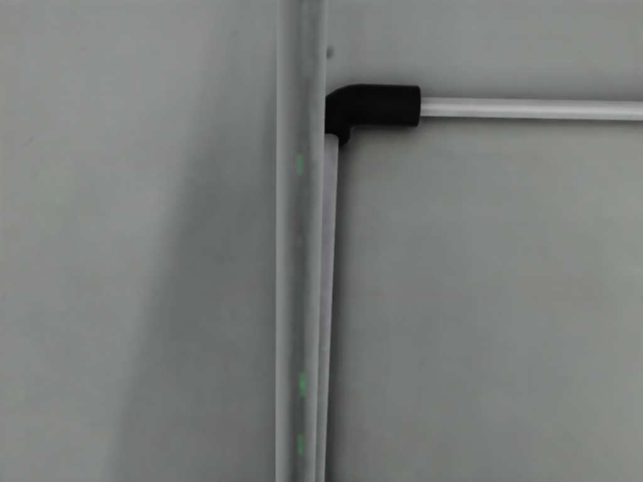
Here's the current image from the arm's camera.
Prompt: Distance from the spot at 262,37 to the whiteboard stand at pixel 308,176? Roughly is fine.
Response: 13cm

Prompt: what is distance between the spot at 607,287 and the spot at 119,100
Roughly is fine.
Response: 13cm

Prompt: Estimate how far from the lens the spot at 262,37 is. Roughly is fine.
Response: 17cm

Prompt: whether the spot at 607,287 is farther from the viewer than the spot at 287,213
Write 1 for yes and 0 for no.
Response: 1

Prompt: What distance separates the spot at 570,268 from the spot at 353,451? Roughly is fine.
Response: 6cm

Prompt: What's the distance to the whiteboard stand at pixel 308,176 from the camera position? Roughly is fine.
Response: 6cm

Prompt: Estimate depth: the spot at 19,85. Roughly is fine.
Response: 17cm

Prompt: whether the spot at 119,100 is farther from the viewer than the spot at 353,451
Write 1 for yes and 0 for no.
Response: 1

